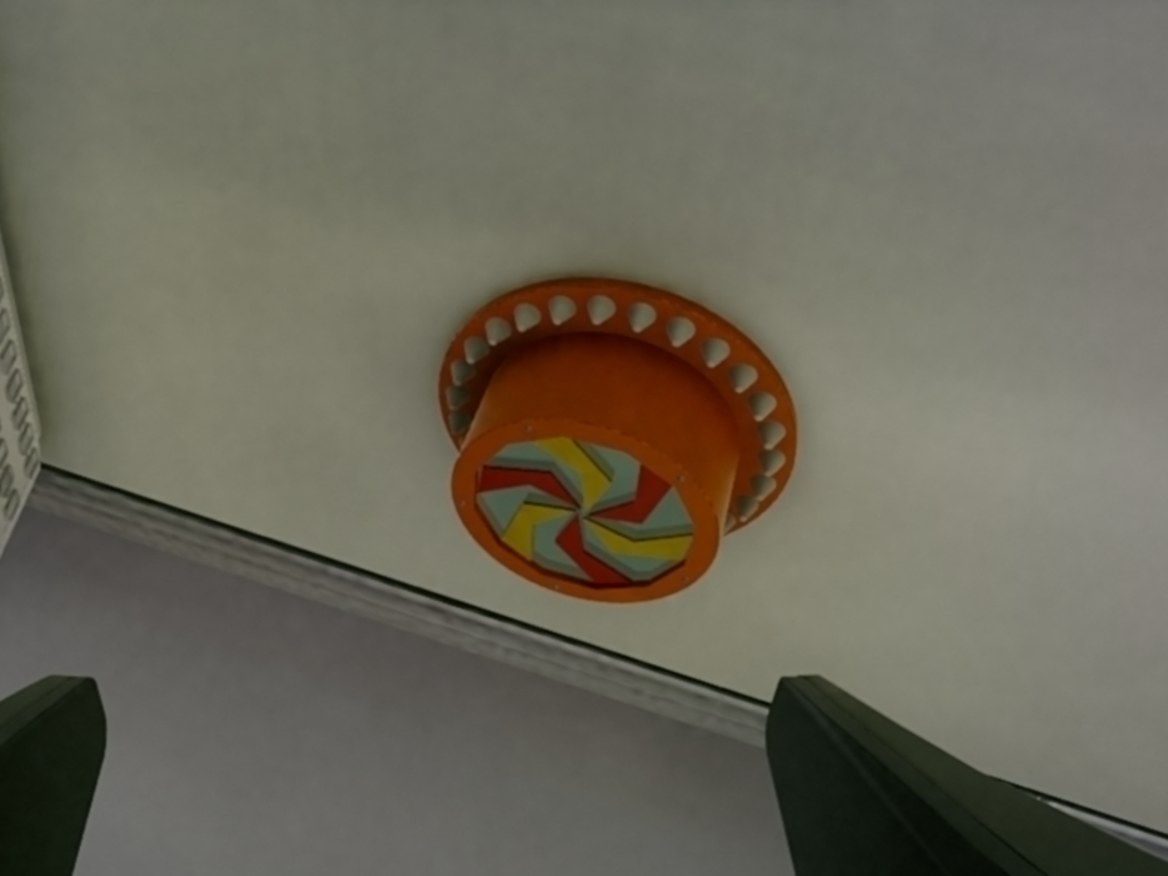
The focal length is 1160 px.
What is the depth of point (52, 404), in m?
0.330
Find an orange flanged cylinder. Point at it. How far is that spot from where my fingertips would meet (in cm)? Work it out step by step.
Where the fingertips would meet: pixel (428, 665), depth ~ 14.0 cm
Orange flanged cylinder: pixel (589, 394), depth ~ 22.5 cm
Ahead = object depth - fingertip depth = 22.5 - 14.0 = 8.5 cm
Right of the fingertips ~ 3.2 cm
Down from the fingertips ~ -3.9 cm
Distance = sqrt(ahead**2 + right**2 + down**2) = sqrt(8.5**2 + 3.2**2 + (-3.9)**2) = 9.9 cm
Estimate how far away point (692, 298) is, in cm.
22.8
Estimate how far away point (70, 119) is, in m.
0.249
